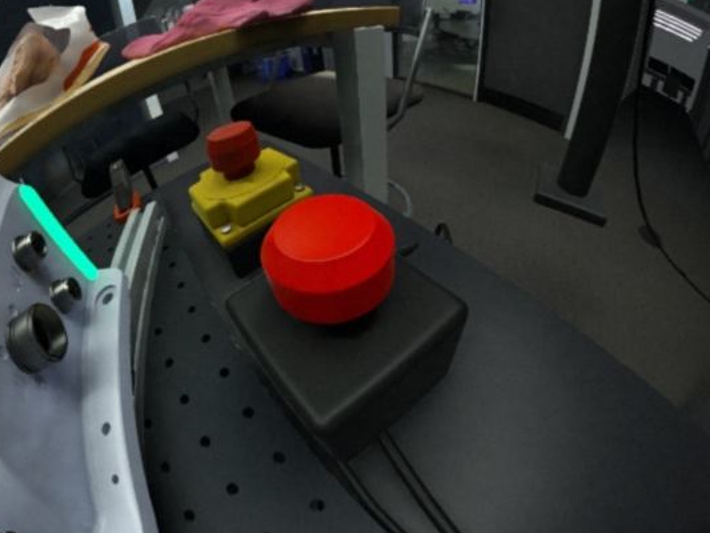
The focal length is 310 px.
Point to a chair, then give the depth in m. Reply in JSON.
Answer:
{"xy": [140, 155], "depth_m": 0.713}

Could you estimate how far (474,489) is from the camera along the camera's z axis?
103 mm

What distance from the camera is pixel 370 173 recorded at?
57.3cm

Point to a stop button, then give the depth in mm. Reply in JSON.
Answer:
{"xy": [345, 355], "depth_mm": 93}

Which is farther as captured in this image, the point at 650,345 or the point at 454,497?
the point at 650,345

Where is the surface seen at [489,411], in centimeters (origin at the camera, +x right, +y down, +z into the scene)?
(6.2, 6.8, 12.7)

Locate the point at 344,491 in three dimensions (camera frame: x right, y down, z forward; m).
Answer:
(-0.005, 0.086, 0.099)

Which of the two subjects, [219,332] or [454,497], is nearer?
[454,497]

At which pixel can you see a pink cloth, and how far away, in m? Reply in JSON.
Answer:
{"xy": [228, 3], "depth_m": 0.280}

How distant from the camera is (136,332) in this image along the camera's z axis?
0.149 m

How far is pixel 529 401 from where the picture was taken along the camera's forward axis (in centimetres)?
12.6

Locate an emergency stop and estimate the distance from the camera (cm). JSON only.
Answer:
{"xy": [241, 204], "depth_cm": 16.8}

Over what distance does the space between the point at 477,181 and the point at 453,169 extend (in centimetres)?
18.7

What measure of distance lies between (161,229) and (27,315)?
163mm

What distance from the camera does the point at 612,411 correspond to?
0.367 feet

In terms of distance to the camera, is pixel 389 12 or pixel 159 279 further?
pixel 389 12

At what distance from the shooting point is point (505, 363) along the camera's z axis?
0.143 metres

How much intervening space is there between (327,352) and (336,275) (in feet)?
0.104

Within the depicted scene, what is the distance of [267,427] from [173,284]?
118mm

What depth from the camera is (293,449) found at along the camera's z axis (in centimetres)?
11.2

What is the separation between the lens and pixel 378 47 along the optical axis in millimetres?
412
